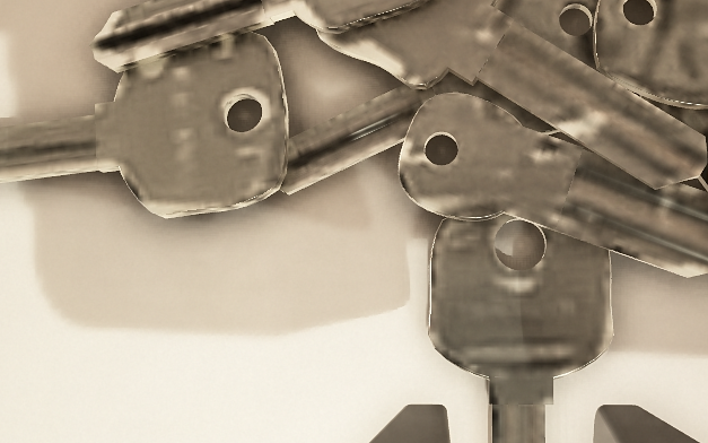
Between the key near (519,358) and the spot at (7,417), what's the distance?
[a] 0.065 meters [b] 0.030 meters
Answer:
a
Between the spot at (339,136) and the spot at (541,409), what's the distance?
[a] 0.042 meters [b] 0.086 meters
Answer:
a
Between the spot at (305,225) and the spot at (35,126), what's the distance?
[a] 0.017 meters [b] 0.008 meters [c] 0.037 meters
Answer:
c
Between the spot at (683,53) and the spot at (666,127), what's the distance? Answer in metres.
Answer:
0.010 meters
What's the distance to the key near (519,358) from the camera position?
[a] 0.040 meters [b] 0.022 meters [c] 0.072 meters [d] 0.129 meters
Answer:
d
